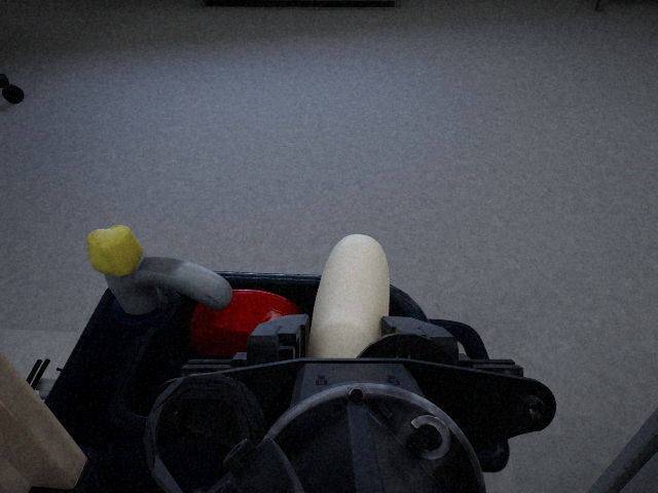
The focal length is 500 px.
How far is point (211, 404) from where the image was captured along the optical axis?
0.12m

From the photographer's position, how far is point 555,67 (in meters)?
1.73

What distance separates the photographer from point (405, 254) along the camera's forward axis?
41.94 inches

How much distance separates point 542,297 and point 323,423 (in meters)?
0.98

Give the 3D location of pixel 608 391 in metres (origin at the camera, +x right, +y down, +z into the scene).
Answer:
(0.456, 0.238, 0.818)

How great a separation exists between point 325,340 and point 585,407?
78.1cm

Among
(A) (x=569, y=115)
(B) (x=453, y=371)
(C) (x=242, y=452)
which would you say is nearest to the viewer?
(C) (x=242, y=452)

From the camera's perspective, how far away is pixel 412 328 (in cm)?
15.7

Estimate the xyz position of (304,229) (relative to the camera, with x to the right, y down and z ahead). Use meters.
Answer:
(-0.055, -0.038, 1.131)

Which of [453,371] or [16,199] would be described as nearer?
[453,371]

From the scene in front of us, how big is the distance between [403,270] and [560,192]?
0.48 m

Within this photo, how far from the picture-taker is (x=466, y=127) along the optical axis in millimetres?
1446

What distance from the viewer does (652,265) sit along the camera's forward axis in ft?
3.37

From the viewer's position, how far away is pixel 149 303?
0.26 metres

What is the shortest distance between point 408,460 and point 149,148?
1453 mm

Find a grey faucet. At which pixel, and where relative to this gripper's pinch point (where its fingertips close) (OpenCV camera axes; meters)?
(117,244), offset (-0.103, -0.039, 0.037)

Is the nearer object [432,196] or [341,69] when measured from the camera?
[432,196]

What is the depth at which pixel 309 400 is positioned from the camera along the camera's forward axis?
0.08 metres
